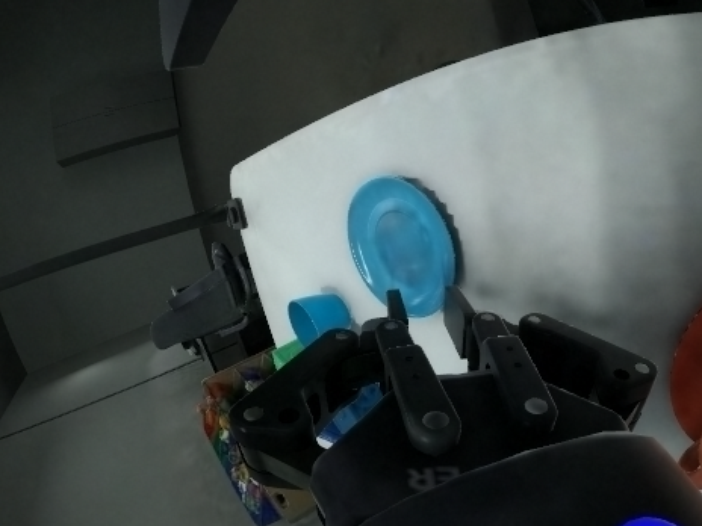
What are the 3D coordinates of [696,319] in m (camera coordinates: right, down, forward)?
(0.136, 0.023, 0.080)

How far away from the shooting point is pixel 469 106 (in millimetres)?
149

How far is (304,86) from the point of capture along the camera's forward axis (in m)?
1.48

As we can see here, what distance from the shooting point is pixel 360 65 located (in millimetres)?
1151

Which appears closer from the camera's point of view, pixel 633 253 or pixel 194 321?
pixel 633 253

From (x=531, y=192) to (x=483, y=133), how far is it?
3.8 centimetres

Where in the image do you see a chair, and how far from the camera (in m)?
[192,304], 1.637 m

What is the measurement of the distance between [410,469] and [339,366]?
5.7cm

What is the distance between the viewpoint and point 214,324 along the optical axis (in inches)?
66.21

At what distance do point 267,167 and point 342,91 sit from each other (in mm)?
1116

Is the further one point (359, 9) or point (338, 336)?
point (359, 9)

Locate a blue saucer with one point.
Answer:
(400, 219)

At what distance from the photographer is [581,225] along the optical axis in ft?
0.41

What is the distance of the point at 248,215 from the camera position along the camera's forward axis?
450mm

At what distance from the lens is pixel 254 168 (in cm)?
38.3

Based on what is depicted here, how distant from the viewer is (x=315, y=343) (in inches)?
4.49

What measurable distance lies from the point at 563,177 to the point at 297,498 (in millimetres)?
1280

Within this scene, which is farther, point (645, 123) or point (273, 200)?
point (273, 200)

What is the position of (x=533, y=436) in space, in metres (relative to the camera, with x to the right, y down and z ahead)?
(0.042, 0.040, 0.063)
